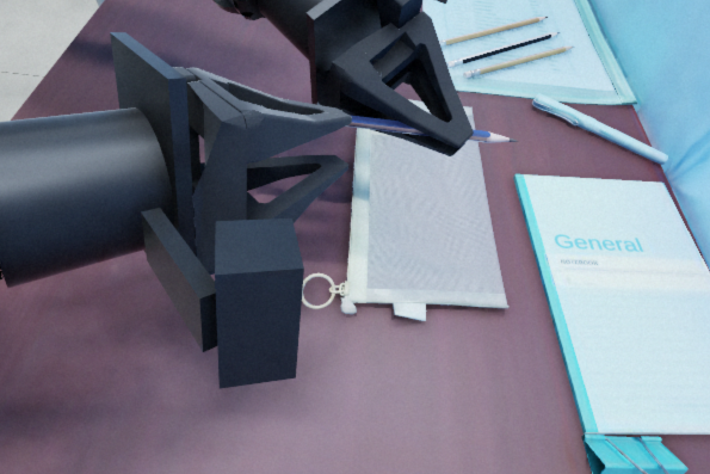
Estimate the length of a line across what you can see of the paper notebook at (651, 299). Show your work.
Actual span ≈ 20.7 cm
Edge pixels: (619, 180), (689, 434)
Span in the image = √((689 - 619)² + (434 - 180)²) = 263 px
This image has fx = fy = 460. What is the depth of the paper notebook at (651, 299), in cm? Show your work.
Depth = focal length × actual span / span in the image = 460 × 20.7 / 263 = 36.2 cm
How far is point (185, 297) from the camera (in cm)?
13.3
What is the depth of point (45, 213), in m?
0.148
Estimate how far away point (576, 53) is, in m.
0.558
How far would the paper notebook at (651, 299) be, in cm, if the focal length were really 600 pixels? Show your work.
Depth = focal length × actual span / span in the image = 600 × 20.7 / 263 = 47.2 cm
